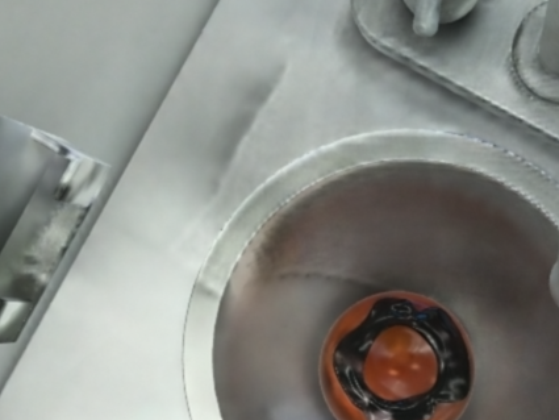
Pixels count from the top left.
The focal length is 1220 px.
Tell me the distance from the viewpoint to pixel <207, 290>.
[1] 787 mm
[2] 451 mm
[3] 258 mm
2
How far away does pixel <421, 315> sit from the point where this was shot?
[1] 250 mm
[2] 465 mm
2
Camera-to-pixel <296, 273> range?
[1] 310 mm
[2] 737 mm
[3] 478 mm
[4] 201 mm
3
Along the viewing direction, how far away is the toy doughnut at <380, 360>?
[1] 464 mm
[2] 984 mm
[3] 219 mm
1
